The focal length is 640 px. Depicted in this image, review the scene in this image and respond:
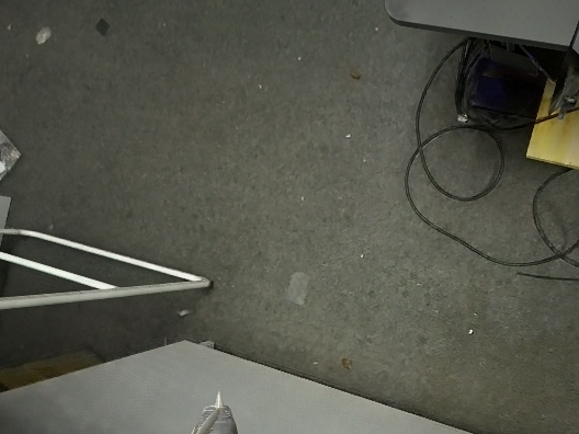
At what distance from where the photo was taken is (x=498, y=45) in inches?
45.11

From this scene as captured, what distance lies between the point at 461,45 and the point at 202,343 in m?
0.827

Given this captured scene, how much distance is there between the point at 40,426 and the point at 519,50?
0.963 m

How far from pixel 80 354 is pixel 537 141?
110.5 cm

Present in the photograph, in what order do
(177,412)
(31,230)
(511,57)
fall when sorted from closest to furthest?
(177,412)
(511,57)
(31,230)

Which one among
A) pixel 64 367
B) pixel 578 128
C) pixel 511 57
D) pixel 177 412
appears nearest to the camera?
pixel 177 412

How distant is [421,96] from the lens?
51.36 inches

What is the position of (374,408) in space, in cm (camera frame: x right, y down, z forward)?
(15.3, 34.4, 115.7)

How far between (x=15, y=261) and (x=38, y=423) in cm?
48.3

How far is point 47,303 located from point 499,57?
905 mm

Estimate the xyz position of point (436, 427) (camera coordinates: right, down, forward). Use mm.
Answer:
(257, 368, 1123)

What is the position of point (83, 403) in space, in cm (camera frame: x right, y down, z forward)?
(-28.5, 25.9, 88.9)

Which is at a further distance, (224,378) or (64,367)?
(64,367)

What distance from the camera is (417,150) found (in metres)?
1.297

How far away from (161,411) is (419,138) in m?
0.731

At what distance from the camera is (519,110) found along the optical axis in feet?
3.808

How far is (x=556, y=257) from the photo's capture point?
3.956ft

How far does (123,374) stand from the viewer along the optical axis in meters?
1.045

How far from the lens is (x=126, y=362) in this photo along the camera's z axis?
1.110 meters

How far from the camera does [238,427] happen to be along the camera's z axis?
925 mm

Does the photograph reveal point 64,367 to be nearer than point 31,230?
Yes

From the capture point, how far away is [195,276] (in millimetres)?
1444

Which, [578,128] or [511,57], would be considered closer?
[578,128]
